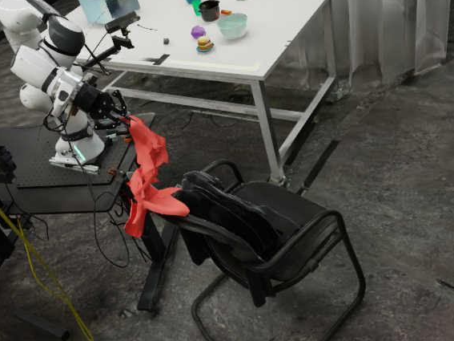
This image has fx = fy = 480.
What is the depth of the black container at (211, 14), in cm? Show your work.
Physical size ≈ 12.4 cm
Edge pixels: (197, 10), (219, 10)
Size in the image = 219 - 197 = 22 px
Distance from the camera = focal length · physical size / size in the image = 480 · 12.4 / 22 = 270.5 cm
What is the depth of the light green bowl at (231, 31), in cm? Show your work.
Physical size ≈ 14.0 cm
Edge pixels: (220, 30), (246, 21)
Size in the image = √((246 - 220)² + (30 - 21)²) = 28 px
Distance from the camera = focal length · physical size / size in the image = 480 · 14.0 / 28 = 240.0 cm
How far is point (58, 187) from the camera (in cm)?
197.4
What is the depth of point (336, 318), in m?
2.06
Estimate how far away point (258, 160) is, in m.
2.95
